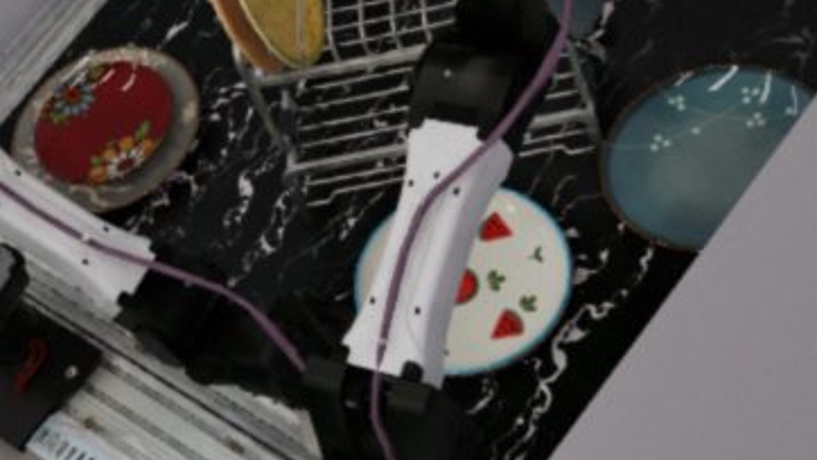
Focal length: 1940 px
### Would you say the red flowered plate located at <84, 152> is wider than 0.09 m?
yes

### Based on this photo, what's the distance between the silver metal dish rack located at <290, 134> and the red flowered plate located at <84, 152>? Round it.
0.3 m

